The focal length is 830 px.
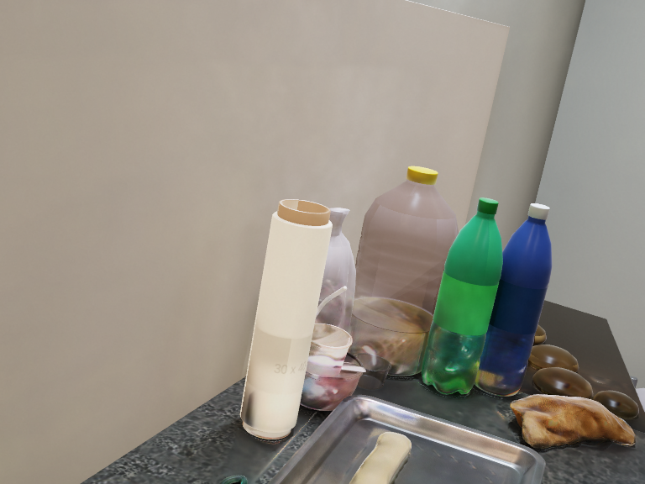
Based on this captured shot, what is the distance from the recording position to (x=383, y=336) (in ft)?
4.414

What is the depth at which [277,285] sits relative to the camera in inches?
41.29

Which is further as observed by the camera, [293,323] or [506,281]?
[506,281]

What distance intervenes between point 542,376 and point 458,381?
0.214 m

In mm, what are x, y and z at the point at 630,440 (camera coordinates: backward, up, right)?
(-1279, -307, 475)

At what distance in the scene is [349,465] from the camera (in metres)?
1.078

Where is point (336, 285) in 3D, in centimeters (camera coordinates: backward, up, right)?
(-129.7, -6.8, 2.2)

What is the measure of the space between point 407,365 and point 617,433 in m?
0.339

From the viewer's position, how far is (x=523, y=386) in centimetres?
145.0

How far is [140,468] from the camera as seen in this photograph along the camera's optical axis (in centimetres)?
99.2

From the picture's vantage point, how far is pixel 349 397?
121.5 cm

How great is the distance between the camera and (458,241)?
129.2 centimetres

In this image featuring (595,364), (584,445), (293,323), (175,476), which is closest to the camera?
(175,476)

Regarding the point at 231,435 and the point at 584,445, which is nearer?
the point at 231,435

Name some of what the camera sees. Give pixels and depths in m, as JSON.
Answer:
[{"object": "green plastic bottle", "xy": [465, 332], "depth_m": 1.299}, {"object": "long dough roll", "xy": [399, 449], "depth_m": 1.094}]

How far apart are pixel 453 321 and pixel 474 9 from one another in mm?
926

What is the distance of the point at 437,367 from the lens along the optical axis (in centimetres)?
132.6

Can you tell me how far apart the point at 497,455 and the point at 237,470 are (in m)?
0.375
